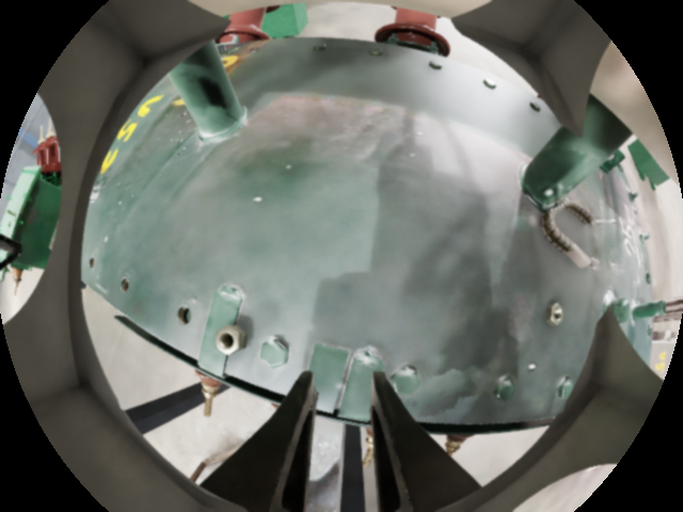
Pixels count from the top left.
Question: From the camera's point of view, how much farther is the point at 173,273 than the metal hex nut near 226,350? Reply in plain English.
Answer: Depth-wise, the point at 173,273 exceeds the metal hex nut near 226,350 by 27 millimetres.

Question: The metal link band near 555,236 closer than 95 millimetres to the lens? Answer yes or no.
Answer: no

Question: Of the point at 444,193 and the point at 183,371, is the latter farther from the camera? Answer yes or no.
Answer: yes

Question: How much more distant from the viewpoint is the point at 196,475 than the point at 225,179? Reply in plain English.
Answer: The depth of the point at 196,475 exceeds that of the point at 225,179 by 470 millimetres.

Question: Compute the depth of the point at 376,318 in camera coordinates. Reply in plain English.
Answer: The distance from the camera to the point at 376,318 comes out to 135 millimetres.

